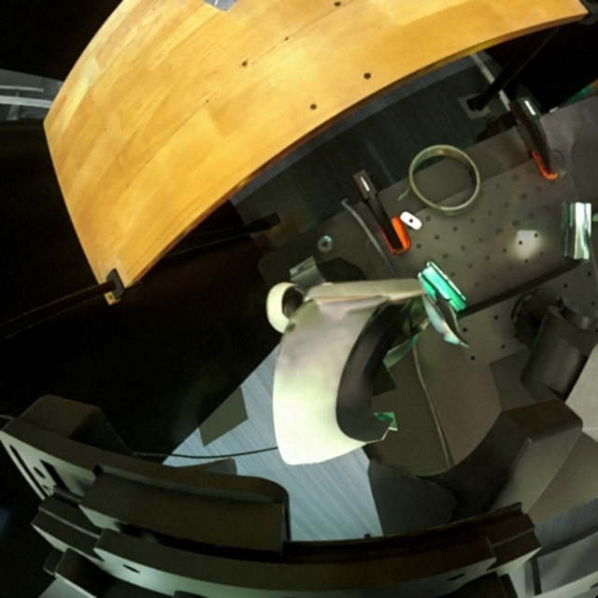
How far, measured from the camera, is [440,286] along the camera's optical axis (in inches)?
12.36

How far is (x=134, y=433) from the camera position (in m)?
0.475

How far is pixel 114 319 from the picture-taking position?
583 millimetres

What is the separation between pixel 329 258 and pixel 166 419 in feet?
1.589

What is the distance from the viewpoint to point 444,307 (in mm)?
268

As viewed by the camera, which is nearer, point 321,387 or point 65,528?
point 65,528

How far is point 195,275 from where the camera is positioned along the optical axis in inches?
35.14

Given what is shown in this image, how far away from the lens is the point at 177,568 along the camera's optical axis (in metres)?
0.020

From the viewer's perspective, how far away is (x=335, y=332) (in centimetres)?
18.6

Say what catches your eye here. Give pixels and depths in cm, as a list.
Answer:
- white headset [338, 363]: 19.2 cm

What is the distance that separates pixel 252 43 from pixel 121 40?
0.341 metres

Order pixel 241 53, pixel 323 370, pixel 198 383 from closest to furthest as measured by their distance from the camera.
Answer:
pixel 323 370 → pixel 241 53 → pixel 198 383

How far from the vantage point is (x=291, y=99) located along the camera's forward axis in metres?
0.314

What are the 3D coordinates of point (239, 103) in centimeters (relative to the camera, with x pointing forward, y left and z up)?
(33.4, 8.2, 27.2)

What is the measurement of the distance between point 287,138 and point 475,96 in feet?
3.410

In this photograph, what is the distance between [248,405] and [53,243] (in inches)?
57.00

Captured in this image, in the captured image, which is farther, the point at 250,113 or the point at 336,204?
the point at 336,204

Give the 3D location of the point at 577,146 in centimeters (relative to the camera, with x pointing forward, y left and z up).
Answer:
(21.9, -37.4, 20.5)
